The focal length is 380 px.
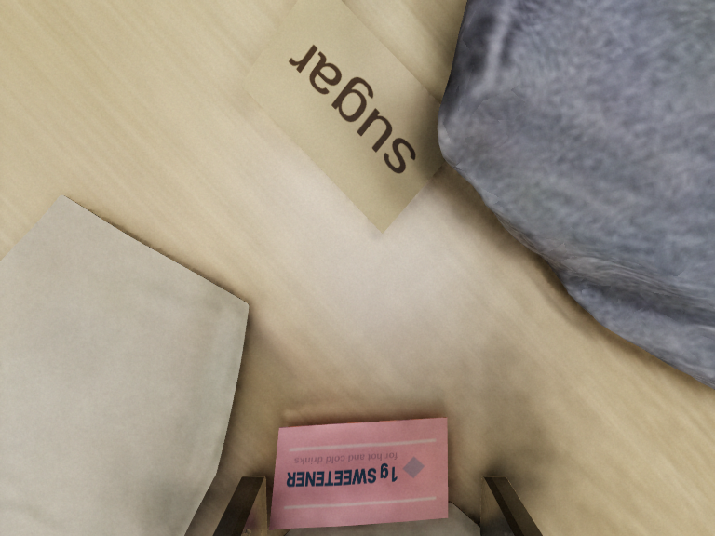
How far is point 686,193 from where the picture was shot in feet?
0.24

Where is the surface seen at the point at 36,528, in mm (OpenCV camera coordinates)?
(-107, 87, 127)

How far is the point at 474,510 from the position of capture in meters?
0.13

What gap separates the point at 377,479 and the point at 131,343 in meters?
0.09

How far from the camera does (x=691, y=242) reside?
0.08 metres

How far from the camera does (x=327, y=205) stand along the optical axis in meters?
0.12

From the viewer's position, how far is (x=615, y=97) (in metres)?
0.07

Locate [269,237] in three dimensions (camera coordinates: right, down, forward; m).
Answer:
(-0.028, -0.010, 0.121)

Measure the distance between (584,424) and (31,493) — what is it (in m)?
0.18

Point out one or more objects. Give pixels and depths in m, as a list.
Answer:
- tan paper sugar packet [328, 113]: 0.114 m
- pink packet [378, 457]: 0.121 m

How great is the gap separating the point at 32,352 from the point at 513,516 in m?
0.15

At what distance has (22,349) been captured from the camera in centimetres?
12.0

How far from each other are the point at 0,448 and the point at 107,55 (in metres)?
0.13

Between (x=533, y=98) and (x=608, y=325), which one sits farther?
(x=608, y=325)

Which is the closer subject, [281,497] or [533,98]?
[533,98]

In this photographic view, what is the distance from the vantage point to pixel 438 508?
0.12 metres

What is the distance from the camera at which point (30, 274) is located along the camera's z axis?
11.9cm

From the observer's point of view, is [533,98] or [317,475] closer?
[533,98]
